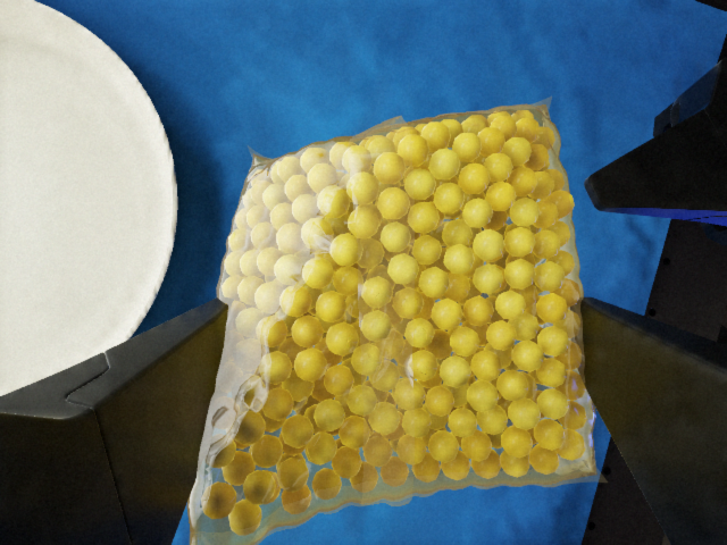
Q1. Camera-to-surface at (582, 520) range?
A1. The camera is 250mm from the surface at (582, 520).

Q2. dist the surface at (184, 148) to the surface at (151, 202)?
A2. I'd say 33mm.

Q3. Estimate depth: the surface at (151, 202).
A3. 236mm or so.

